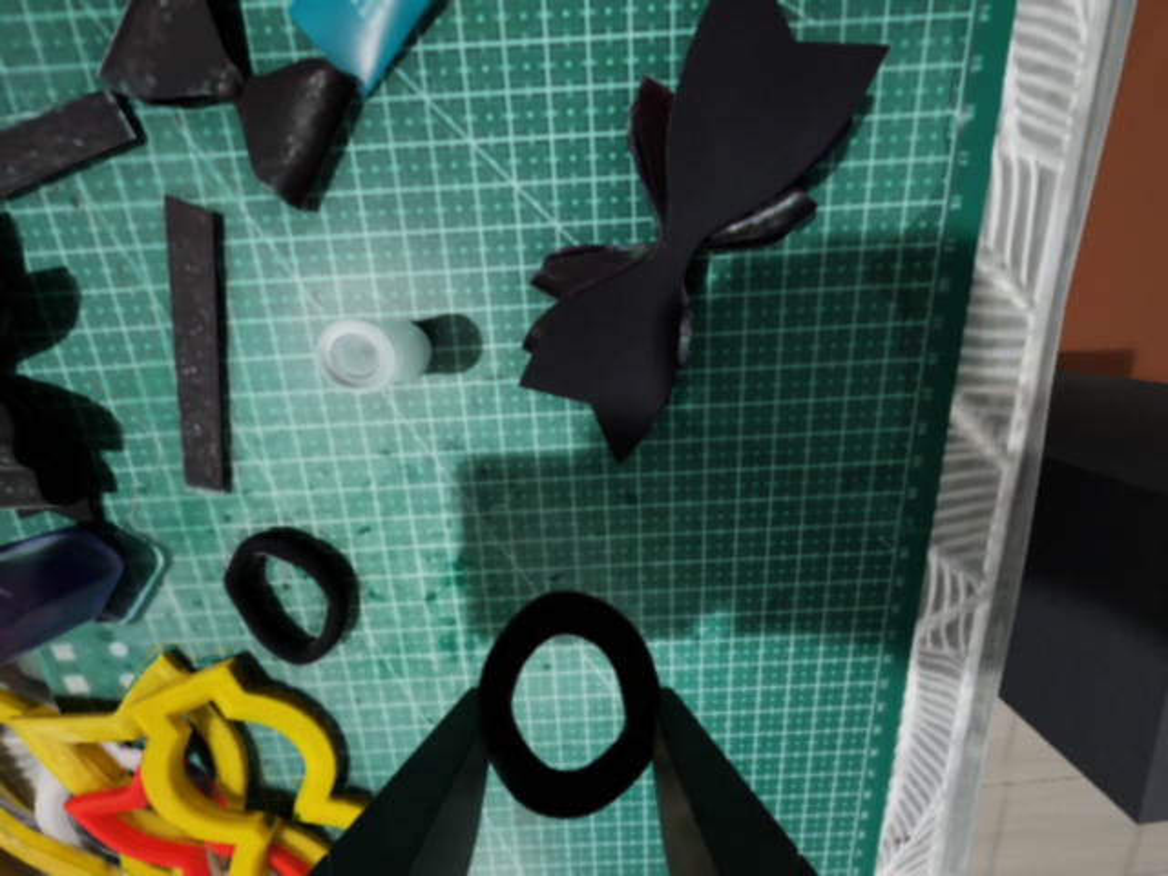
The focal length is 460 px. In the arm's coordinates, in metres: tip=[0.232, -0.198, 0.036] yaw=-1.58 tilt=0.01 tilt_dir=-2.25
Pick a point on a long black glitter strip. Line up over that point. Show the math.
Long black glitter strip: at (199, 287)
Where the gripper would land: (570, 554)
Gap right in the image ≈ -0.097 m
Gap up in the image ≈ 0.081 m
Image right, in the arm's axes = (cos(yaw), sin(yaw)) = (cos(-1.58), sin(-1.58)) = (-0.009, -1.000)
Image up, in the arm's axes = (-sin(yaw), cos(yaw)) = (1.000, -0.009)
Move = gap right × image right + gap up × image up = -0.097 × (-0.009, -1.000) + 0.081 × (1.000, -0.009) = (0.082, 0.096) m
Target = tip + move = (0.232, -0.198) + (0.082, 0.096) = (0.314, -0.102) m
Distance to move = √(0.082² + 0.096²) = 0.126 m
Already lined up (within 0.02 m)? 0.126 ≥ 0.02, so no
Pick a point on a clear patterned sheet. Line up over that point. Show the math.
Clear patterned sheet: at (982, 495)
Where the gripper would land: (570, 554)
Gap right in the image ≈ 0.130 m
Gap up in the image ≈ 0.020 m
Image right, in the arm's axes = (cos(yaw), sin(yaw)) = (cos(-1.58), sin(-1.58)) = (-0.009, -1.000)
Image up, in the arm's axes = (-sin(yaw), cos(yaw)) = (1.000, -0.009)
Move = gap right × image right + gap up × image up = 0.130 × (-0.009, -1.000) + 0.020 × (1.000, -0.009) = (0.019, -0.130) m
Target = tip + move = (0.232, -0.198) + (0.019, -0.130) = (0.251, -0.328) m
Distance to move = √(0.019² + (-0.130)²) = 0.131 m
Already lined up (within 0.02 m)? 0.131 ≥ 0.02, so no
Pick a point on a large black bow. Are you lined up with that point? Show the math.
Large black bow: at (761, 75)
Where the gripper would land: (570, 554)
Gap right in the image ≈ 0.040 m
Gap up in the image ≈ 0.120 m
Image right, in the arm's axes = (cos(yaw), sin(yaw)) = (cos(-1.58), sin(-1.58)) = (-0.009, -1.000)
Image up, in the arm's axes = (-sin(yaw), cos(yaw)) = (1.000, -0.009)
Move = gap right × image right + gap up × image up = 0.040 × (-0.009, -1.000) + 0.120 × (1.000, -0.009) = (0.120, -0.041) m
Target = tip + move = (0.232, -0.198) + (0.120, -0.041) = (0.352, -0.239) m
Distance to move = √(0.120² + (-0.041)²) = 0.127 m
Lined up (within 0.02 m)? 0.127 ≥ 0.02, so no
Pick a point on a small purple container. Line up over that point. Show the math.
Small purple container: at (37, 586)
Where the gripper would land: (570, 554)
Gap right in the image ≈ -0.140 m
Gap up in the image ≈ 0.005 m (measured parallel to the ground, though from here the point appears below the landing spot)
Image right, in the arm's axes = (cos(yaw), sin(yaw)) = (cos(-1.58), sin(-1.58)) = (-0.009, -1.000)
Image up, in the arm's axes = (-sin(yaw), cos(yaw)) = (1.000, -0.009)
Move = gap right × image right + gap up × image up = -0.140 × (-0.009, -1.000) + 0.005 × (1.000, -0.009) = (0.006, 0.140) m
Target = tip + move = (0.232, -0.198) + (0.006, 0.140) = (0.238, -0.058) m
Distance to move = √(0.006² + 0.140²) = 0.140 m
Already lined up (within 0.02 m)? 0.140 ≥ 0.02, so no
